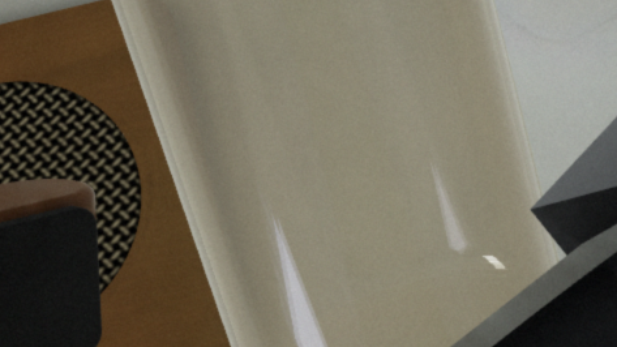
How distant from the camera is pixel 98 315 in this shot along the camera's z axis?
135mm

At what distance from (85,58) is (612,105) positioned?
205 mm

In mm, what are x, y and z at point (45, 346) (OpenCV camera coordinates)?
(-36, 24, 128)

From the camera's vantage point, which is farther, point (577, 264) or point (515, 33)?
point (515, 33)

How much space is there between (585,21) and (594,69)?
2.1 centimetres

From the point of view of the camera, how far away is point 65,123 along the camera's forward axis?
13.81 inches

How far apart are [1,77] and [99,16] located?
1.74 inches

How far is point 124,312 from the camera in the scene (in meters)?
0.33

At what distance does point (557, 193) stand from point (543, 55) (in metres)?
0.34

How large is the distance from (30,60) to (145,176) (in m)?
0.07

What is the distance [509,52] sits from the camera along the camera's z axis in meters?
0.36

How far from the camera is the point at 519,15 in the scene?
0.36 meters

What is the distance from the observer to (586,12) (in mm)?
363

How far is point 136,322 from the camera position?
325 millimetres

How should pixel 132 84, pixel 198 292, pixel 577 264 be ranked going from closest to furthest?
pixel 577 264
pixel 198 292
pixel 132 84

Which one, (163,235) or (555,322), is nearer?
(555,322)

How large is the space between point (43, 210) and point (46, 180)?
15mm

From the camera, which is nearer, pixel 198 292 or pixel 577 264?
pixel 577 264

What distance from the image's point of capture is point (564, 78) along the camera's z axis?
0.35 meters

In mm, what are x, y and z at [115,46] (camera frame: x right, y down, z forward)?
(-75, -50, 360)

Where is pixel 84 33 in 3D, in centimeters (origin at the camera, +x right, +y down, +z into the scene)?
(-8.8, -5.5, 36.2)

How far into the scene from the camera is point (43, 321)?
0.417ft

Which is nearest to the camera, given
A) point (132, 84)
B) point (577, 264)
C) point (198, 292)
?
point (577, 264)
